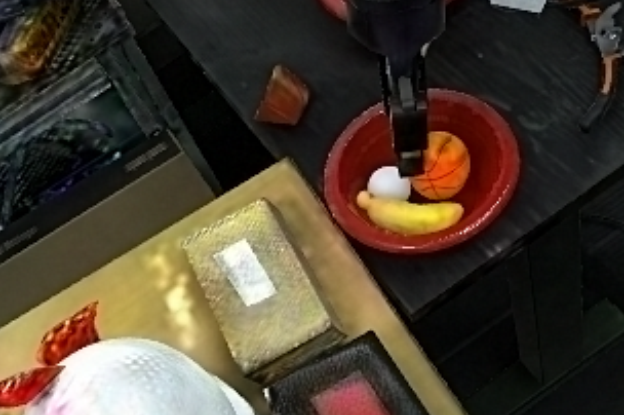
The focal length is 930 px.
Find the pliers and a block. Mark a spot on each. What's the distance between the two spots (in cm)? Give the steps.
Pliers: at (596, 19), depth ≈ 92.4 cm
Block: at (290, 89), depth ≈ 95.8 cm
Gap in the image plane ≈ 31.0 cm
Depth gap = 95.8 - 92.4 = 3.4 cm
Distance = √(gap in the image plane² + depth gap²) = √(31.0² + 3.4²) = 31.2 cm
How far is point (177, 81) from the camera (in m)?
2.083
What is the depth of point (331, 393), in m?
0.730
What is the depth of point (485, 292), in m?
1.635
